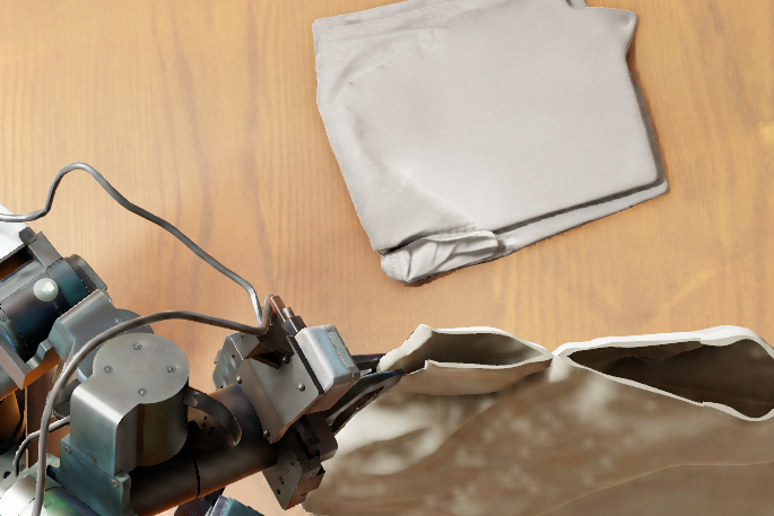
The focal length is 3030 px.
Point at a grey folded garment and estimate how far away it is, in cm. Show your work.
Pixel: (527, 131)
Edges: (335, 157), (640, 88)
Size in the image = √((640 - 335)² + (157 - 88)²) = 313 px
Actual size ≈ 26.9 cm
Distance = focal length × actual size / size in the image = 3030 × 26.9 / 313 = 260.4 cm
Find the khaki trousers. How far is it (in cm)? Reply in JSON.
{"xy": [516, 454], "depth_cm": 199.6}
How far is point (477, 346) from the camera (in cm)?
193.0
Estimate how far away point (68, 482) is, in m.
1.826
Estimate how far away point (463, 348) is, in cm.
193.1
